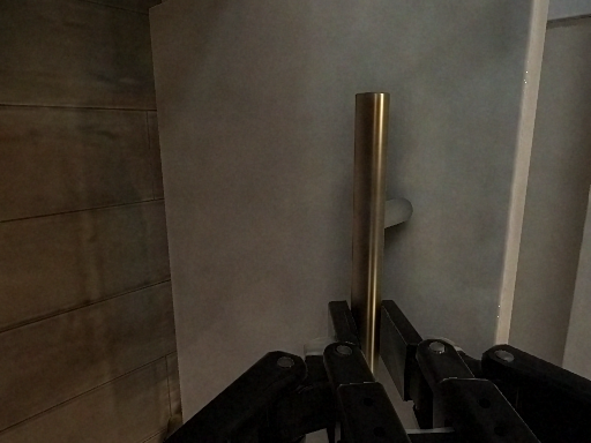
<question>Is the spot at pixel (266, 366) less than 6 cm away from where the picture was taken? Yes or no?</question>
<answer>No</answer>
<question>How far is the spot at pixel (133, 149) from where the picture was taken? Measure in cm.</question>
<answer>86.8 cm</answer>
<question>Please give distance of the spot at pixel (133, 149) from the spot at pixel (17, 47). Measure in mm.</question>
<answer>261 mm</answer>
